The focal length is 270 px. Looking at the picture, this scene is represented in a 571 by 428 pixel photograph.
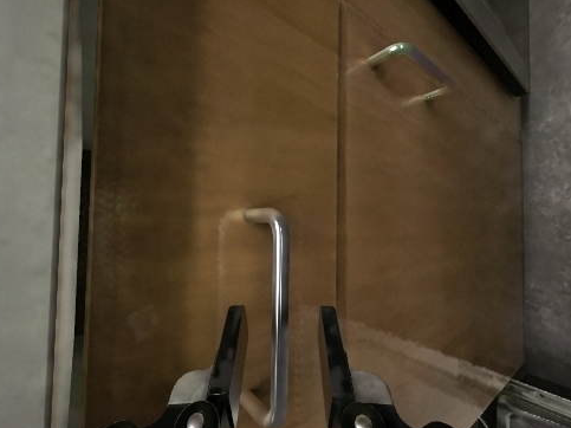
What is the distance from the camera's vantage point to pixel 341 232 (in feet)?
0.675

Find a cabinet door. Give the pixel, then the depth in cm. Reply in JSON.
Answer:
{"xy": [438, 338], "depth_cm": 30.3}

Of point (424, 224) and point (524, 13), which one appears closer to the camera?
point (424, 224)

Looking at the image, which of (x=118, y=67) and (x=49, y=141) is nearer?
(x=49, y=141)

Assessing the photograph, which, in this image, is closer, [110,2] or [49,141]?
[49,141]

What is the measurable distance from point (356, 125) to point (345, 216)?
77 millimetres

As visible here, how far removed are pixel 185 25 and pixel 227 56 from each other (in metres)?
0.024

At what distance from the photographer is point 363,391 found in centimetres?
8.3

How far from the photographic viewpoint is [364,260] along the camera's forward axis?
0.223m

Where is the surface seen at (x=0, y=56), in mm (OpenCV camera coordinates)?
(-89, -49, 83)

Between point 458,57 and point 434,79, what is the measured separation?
94mm

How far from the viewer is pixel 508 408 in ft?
1.549

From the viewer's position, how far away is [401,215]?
0.260 m

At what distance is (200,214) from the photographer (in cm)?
13.5

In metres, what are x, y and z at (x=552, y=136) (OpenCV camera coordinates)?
(0.608, -0.176, 0.603)

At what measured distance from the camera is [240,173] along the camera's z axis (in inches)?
5.90

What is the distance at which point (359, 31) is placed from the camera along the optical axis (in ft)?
0.740

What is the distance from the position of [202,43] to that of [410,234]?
0.242m
